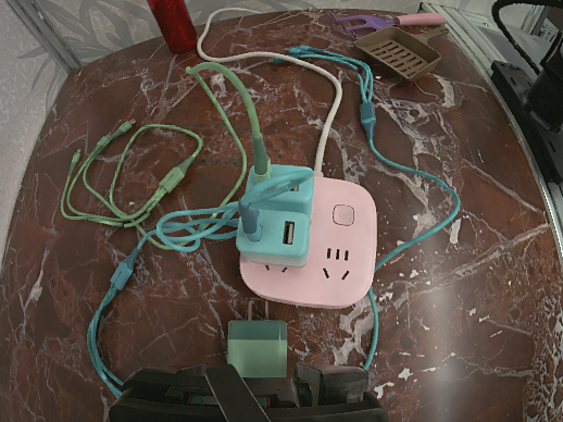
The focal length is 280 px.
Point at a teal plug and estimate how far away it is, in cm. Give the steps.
Position in the image: (262, 233)
Edges: (236, 233), (309, 241)
Size in pixels = sqrt((309 - 236)**2 + (241 - 233)**2) = 73 px
Physical size ~ 4.0 cm
Depth = focal length * physical size / size in pixels = 280 * 4.0 / 73 = 15.3 cm
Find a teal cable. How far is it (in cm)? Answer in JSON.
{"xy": [370, 118], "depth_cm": 24.5}
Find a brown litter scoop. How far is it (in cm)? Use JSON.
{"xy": [386, 36], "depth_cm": 28.8}
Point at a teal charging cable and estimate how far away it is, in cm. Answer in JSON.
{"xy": [274, 181], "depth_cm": 10.7}
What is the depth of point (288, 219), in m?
0.154
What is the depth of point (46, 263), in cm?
26.8
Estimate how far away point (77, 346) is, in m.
0.232
